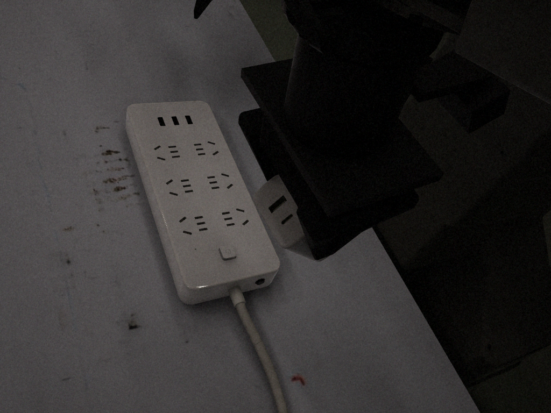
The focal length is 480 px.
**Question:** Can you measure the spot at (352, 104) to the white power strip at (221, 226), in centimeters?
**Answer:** 23.4 centimeters.

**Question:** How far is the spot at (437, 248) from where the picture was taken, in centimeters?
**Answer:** 69.7 centimeters.

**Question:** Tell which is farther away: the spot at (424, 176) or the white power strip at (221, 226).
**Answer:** The white power strip at (221, 226).

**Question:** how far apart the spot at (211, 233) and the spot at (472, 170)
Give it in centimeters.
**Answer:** 35.1 centimeters.

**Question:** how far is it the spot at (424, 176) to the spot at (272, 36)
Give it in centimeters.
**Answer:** 181.1 centimeters.

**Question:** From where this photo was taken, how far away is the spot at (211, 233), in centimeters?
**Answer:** 41.0 centimeters.

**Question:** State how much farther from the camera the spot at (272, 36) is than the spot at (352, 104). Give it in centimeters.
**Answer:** 171.2 centimeters.

